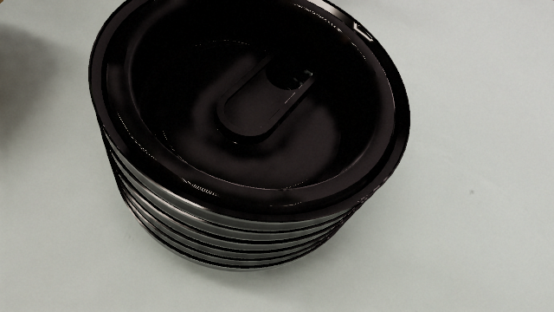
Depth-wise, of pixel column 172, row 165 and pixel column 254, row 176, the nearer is pixel column 172, row 165.
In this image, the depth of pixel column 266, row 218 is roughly 3 in.
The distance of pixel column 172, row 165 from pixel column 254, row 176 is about 1 in.
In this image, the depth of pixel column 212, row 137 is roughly 4 in.
